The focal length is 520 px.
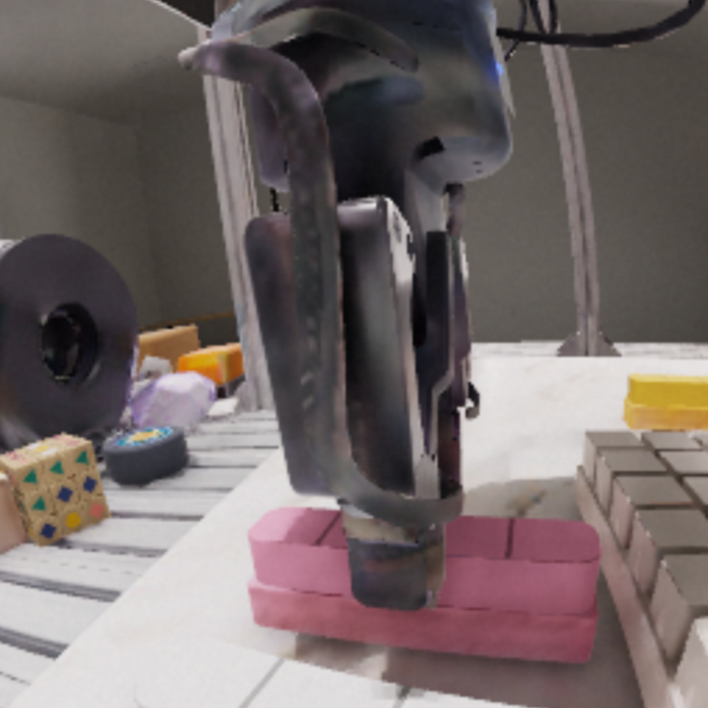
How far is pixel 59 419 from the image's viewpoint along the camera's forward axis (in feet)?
1.455

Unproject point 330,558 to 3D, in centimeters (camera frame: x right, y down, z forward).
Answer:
(-0.7, 6.8, 16.5)

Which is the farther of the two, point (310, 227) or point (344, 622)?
point (344, 622)

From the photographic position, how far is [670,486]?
0.178 metres

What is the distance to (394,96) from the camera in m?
0.115

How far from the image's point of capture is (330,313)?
8.3cm

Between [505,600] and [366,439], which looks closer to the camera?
[366,439]

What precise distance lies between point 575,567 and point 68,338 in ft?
1.787

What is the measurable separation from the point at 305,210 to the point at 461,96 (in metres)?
0.066

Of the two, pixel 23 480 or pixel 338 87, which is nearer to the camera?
pixel 338 87

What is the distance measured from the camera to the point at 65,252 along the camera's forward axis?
18.28 inches

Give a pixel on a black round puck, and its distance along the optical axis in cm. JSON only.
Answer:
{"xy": [163, 461], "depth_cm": 36.9}

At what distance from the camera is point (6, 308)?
1.307 feet

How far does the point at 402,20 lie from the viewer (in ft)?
0.368

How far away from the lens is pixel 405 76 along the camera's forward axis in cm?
11.4

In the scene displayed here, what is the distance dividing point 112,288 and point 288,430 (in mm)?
493

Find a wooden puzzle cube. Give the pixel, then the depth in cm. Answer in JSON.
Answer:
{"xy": [54, 494], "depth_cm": 27.6}

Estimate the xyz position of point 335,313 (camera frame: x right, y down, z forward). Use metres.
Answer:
(-0.003, -0.006, 0.082)

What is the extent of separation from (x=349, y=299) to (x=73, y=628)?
0.657 ft
